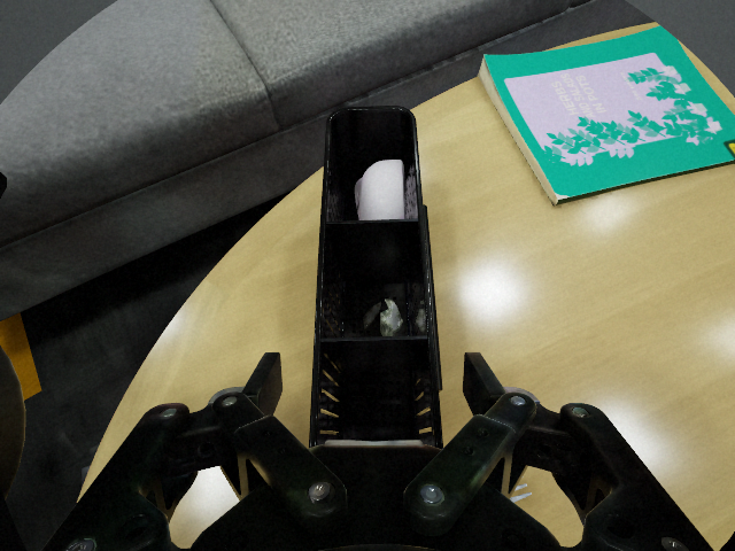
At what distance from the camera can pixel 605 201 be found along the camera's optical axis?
14.24 inches

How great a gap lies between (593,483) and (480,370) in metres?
0.055

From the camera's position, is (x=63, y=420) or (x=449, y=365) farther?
(x=63, y=420)

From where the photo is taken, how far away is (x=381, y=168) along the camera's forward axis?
0.865ft

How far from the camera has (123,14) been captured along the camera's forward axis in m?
0.660

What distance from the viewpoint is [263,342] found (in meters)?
0.306

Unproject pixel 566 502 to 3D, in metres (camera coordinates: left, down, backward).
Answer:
(-0.139, 0.159, -0.260)

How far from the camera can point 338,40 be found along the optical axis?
24.33 inches

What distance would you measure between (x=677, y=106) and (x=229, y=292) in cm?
50.3

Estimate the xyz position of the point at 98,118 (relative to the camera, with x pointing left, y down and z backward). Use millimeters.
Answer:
(412, -240, -567)

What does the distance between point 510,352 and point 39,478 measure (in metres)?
0.970

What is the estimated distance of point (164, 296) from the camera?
90.9 cm

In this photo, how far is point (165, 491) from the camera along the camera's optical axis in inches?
4.67

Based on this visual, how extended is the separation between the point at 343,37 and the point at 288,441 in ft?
2.241

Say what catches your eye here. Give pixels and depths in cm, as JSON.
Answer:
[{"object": "crumpled silvery wrapper", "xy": [389, 326], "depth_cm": 29.0}]

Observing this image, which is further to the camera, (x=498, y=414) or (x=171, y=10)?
(x=171, y=10)

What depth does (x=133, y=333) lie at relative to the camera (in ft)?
2.864

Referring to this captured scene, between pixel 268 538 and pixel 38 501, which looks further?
pixel 38 501
